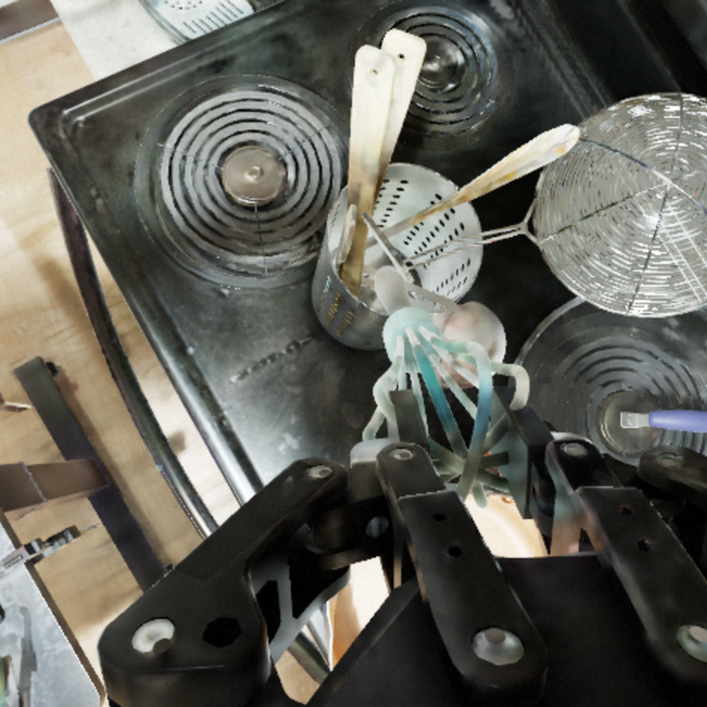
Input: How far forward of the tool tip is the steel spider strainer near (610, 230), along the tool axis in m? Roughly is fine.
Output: ~0.21 m
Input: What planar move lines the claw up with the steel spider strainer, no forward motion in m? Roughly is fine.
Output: right by 0.14 m, up by 0.03 m
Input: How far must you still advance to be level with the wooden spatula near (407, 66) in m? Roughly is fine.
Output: ~0.22 m
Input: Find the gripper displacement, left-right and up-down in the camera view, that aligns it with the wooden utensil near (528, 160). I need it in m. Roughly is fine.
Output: right by 0.09 m, up by 0.07 m
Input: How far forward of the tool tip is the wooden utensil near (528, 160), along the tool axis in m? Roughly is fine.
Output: ~0.23 m
